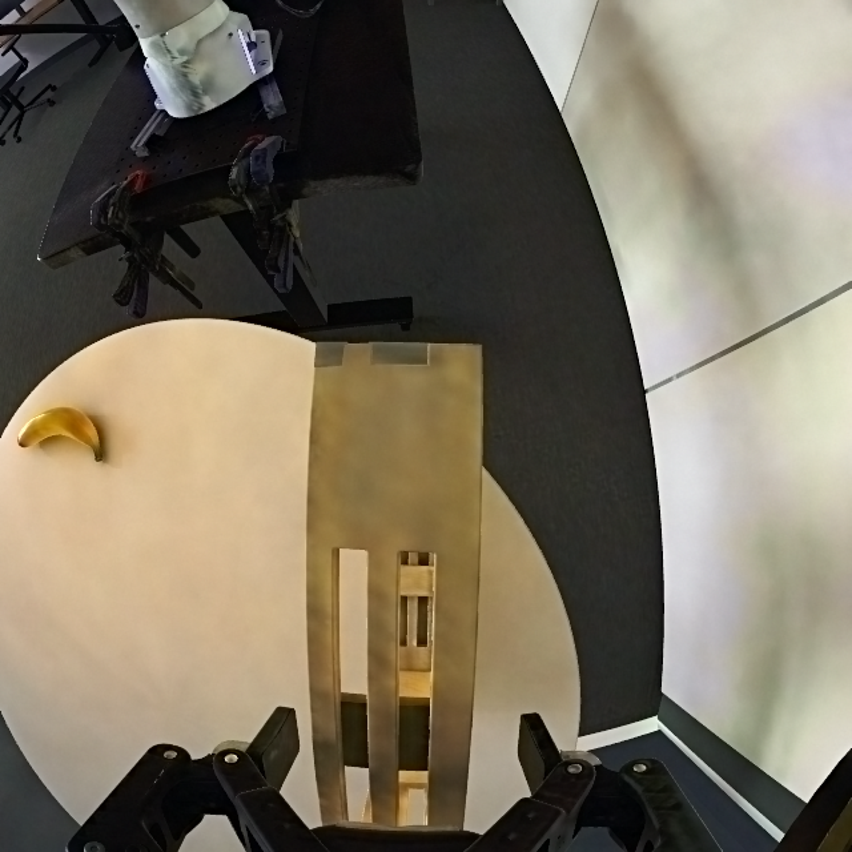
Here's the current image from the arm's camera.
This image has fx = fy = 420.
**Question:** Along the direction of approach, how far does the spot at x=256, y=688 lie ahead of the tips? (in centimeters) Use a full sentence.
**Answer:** The along-axis distance from the fingertips to the spot at x=256, y=688 works out to 26.8 cm.

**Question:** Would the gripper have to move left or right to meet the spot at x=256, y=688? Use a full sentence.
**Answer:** The lateral correction needed for the spot at x=256, y=688 is to the left.

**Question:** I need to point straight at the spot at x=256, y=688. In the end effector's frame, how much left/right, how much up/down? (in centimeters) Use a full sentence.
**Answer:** Aligning the claw with the spot at x=256, y=688 in the tool frame takes 18.5 cm left and 14.0 cm down.

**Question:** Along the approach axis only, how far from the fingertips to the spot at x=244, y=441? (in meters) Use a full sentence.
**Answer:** Ignoring sideways offset, the spot at x=244, y=441 is ahead of the fingertips along the gripper's pointing direction by 0.267 m.

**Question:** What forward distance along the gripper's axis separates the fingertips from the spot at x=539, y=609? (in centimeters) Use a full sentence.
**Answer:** Projected onto the approach axis, the distance from the fingertips to the spot at x=539, y=609 comes to 26.6 cm.

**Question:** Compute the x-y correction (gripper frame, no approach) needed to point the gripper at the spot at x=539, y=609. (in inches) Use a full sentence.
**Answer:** The in-plane displacement from the gripper axis to the spot at x=539, y=609 amounts to 5.0 in right and 1.3 in down.

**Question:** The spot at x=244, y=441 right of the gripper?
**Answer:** no

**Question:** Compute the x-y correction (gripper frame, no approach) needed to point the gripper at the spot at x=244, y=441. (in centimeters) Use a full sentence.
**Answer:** The alignment correction needed for the spot at x=244, y=441 in the end effector's frame is 19.0 cm left and 14.5 cm up.

